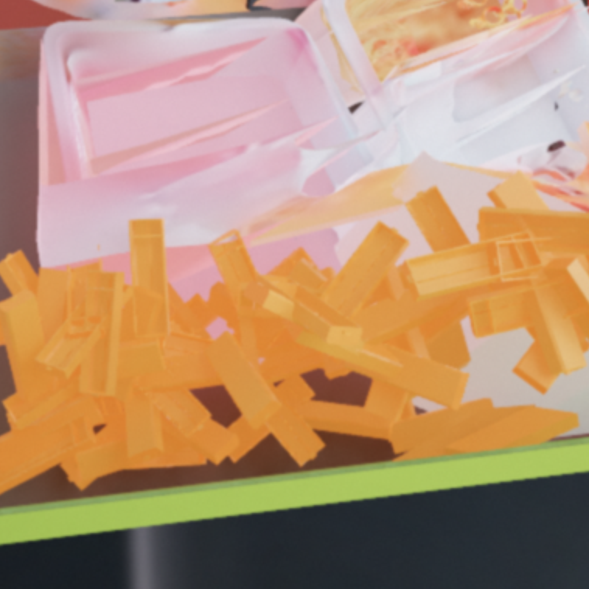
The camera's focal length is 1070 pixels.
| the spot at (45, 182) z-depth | 104 cm |
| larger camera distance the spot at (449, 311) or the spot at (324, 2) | The spot at (324, 2) |
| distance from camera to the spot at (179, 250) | 102 cm |
